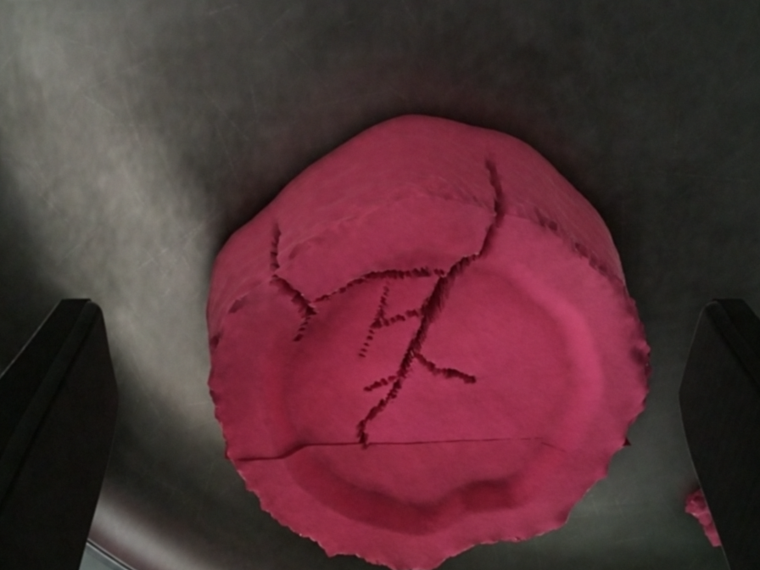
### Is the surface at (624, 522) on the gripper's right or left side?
right

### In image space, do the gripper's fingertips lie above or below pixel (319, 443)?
above

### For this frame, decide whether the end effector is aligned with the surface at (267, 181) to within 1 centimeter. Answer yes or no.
no

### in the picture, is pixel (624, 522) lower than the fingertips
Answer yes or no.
yes

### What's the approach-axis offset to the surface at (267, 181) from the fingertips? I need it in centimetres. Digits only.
2.3

